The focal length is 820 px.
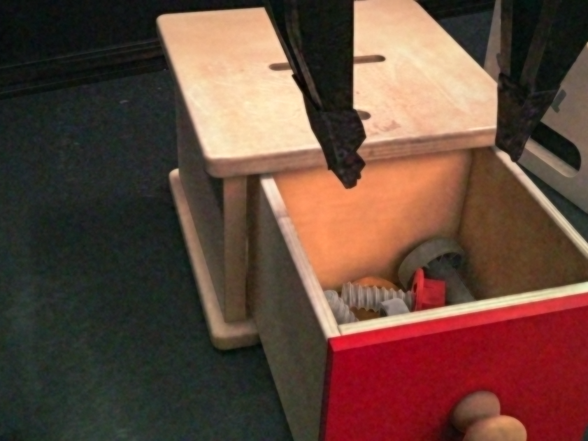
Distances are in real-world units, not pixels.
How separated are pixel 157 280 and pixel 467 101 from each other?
7.28 inches

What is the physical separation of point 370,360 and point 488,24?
20.91 inches

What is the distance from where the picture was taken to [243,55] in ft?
1.322

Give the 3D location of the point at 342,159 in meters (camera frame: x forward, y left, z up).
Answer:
(0.283, -0.017, 0.021)

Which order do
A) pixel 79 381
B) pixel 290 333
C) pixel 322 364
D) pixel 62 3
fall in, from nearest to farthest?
pixel 322 364
pixel 290 333
pixel 79 381
pixel 62 3

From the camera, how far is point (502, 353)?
0.284 metres

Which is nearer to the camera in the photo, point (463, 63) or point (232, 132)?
point (232, 132)

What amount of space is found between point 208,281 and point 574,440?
0.619 feet

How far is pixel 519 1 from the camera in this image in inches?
11.71

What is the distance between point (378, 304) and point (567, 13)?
0.159 meters

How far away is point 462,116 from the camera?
0.363 metres

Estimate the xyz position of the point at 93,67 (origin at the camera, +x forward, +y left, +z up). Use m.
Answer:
(0.601, 0.148, 0.112)

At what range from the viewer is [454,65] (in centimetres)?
40.3

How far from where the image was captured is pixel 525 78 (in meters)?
0.291

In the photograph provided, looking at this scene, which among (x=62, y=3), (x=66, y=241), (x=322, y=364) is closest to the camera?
(x=322, y=364)

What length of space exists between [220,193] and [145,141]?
206 mm

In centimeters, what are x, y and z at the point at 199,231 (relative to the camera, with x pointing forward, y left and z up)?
(43.5, 5.0, -0.6)

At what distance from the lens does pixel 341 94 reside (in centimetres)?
26.6

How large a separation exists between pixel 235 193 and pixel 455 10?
462mm

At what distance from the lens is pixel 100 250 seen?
0.452 m

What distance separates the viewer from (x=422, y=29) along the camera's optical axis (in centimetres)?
43.8

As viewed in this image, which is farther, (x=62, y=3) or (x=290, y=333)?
(x=62, y=3)

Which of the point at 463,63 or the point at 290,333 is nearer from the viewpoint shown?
the point at 290,333
